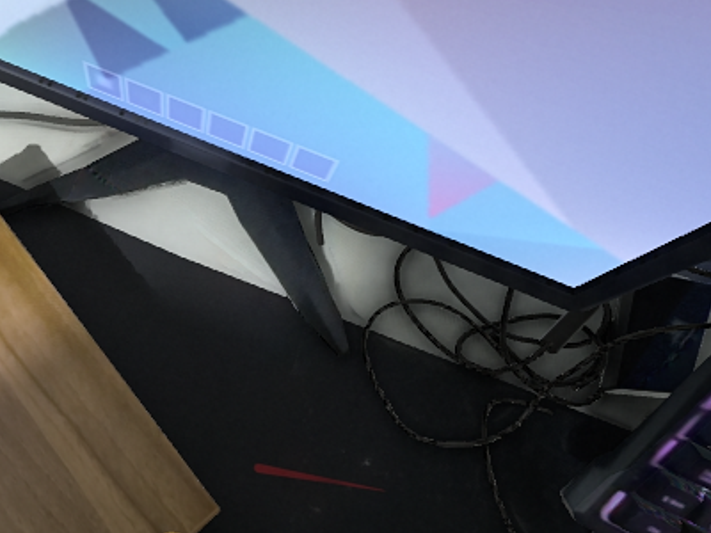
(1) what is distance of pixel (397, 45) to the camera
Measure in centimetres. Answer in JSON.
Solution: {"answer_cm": 26.5}
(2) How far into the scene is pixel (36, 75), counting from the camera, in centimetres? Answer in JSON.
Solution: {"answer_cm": 34.1}
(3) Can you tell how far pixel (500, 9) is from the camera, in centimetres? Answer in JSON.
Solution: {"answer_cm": 24.1}
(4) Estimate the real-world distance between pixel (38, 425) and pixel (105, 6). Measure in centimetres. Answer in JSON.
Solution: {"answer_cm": 24.2}
